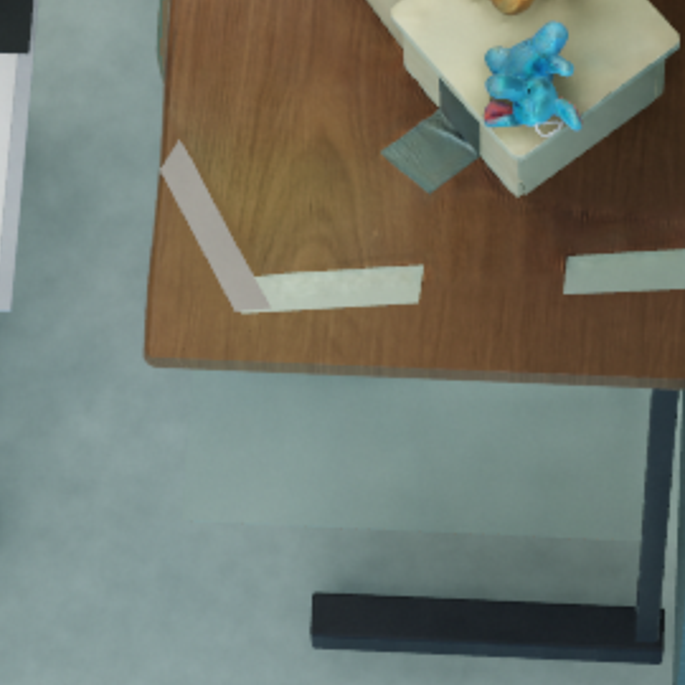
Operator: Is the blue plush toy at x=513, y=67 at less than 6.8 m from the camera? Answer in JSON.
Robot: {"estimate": true}
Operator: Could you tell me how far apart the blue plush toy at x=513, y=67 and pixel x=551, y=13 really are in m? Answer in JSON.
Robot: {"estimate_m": 0.07}
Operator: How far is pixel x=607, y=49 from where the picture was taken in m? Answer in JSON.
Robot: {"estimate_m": 3.40}
